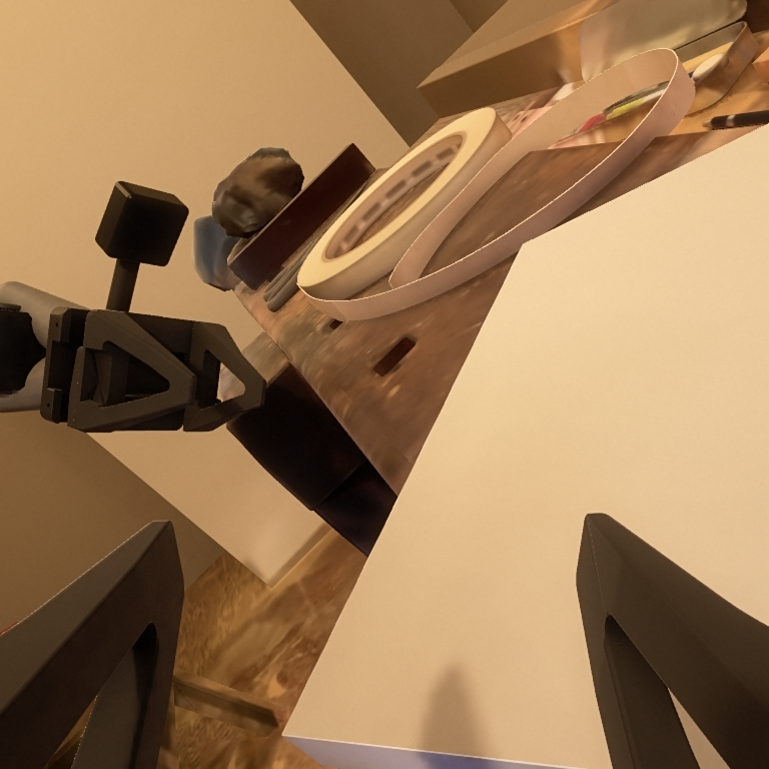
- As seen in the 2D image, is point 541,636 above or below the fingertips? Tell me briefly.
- In the 2D image, point 541,636 is below the fingertips.
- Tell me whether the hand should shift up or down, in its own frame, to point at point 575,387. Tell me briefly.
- You'd move down.
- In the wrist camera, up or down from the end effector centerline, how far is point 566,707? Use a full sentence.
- In the tool frame, the up-or-down offset from the tool line to point 566,707 is 6.5 cm down.
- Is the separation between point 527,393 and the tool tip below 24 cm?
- Yes
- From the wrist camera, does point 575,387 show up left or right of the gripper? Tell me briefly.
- Relative to the gripper, point 575,387 is on the right.
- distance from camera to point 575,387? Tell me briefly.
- The distance between the lens and point 575,387 is 25.8 cm.
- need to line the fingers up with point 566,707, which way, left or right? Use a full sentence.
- Aligning the TCP with point 566,707 requires a shift to the right.
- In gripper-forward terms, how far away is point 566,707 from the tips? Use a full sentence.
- The along-axis distance from the fingertips to point 566,707 works out to 2.0 cm.
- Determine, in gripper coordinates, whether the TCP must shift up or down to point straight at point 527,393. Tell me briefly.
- The gripper should go down.
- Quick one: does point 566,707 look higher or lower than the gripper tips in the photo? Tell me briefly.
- In the photo, point 566,707 appears lower than the gripper tips.
